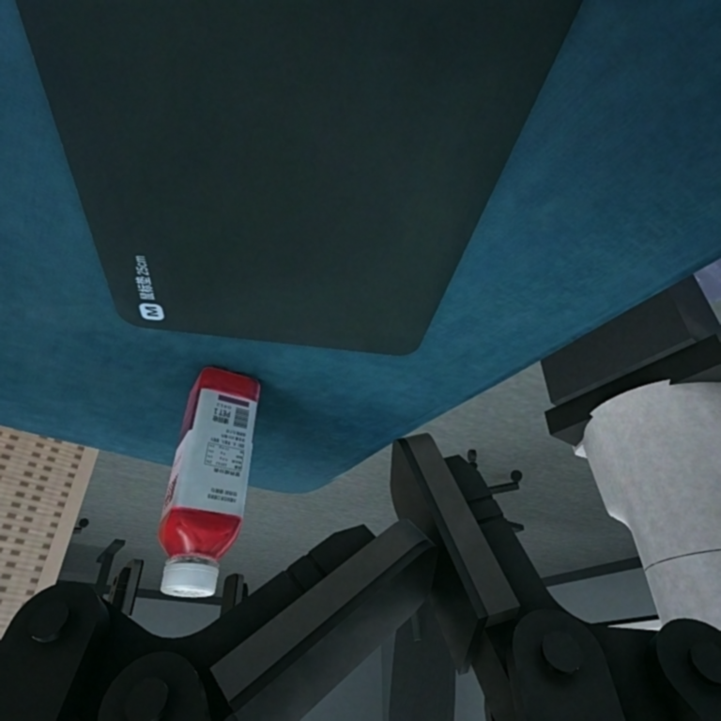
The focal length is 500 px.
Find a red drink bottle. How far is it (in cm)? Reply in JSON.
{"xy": [207, 456], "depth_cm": 40.6}
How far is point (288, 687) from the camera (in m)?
0.069
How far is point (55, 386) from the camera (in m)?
0.484
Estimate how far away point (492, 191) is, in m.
0.299
